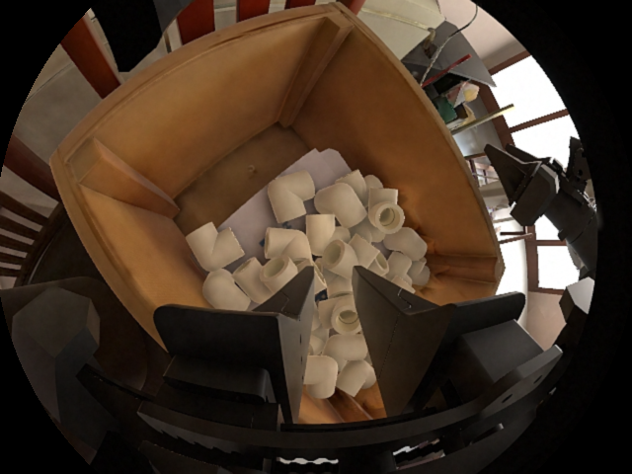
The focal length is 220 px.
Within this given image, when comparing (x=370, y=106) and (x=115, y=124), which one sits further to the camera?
(x=370, y=106)

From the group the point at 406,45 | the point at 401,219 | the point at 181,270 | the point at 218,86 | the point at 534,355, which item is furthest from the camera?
the point at 406,45

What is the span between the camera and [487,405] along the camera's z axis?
0.023m

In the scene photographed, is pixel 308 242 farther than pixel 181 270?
Yes

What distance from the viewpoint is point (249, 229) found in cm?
24.1

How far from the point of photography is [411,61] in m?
0.550

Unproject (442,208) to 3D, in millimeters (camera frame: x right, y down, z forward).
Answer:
(165, -37, 254)

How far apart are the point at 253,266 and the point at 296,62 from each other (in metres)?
0.242

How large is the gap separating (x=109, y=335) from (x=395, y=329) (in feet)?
1.186

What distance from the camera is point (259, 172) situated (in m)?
0.362

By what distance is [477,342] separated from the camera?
0.118 ft

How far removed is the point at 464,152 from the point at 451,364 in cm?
170.7

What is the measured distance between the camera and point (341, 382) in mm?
218

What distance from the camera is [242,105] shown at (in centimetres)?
23.0

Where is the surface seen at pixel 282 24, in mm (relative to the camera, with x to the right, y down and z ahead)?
(-28, -180, 124)

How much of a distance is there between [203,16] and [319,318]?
323 mm

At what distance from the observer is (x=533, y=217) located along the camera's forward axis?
134 mm

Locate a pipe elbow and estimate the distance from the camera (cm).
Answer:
(350, 202), 22.9 cm
